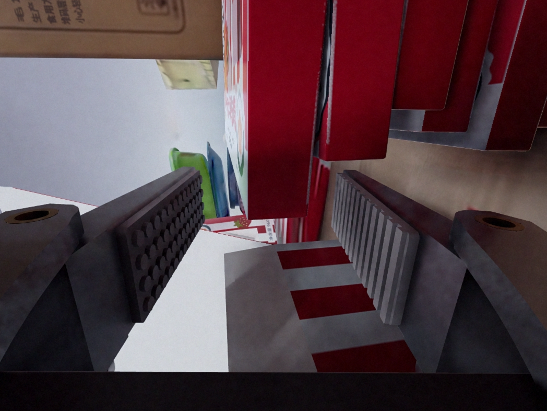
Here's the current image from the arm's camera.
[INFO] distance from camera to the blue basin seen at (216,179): 791 millimeters
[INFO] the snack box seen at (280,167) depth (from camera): 93 millimeters
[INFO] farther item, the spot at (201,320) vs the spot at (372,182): the spot at (201,320)
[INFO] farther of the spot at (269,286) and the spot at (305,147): the spot at (269,286)
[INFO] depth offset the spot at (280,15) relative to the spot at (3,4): -192 millimeters
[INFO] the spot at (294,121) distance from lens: 88 millimeters
